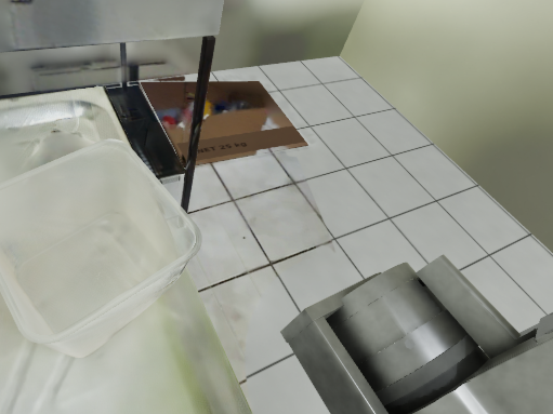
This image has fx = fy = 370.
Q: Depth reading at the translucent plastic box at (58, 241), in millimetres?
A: Its depth is about 328 millimetres.
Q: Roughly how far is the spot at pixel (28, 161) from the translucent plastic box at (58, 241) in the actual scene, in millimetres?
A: My estimate is 112 millimetres.
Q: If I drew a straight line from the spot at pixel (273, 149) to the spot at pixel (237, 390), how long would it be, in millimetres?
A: It's about 1568 millimetres.
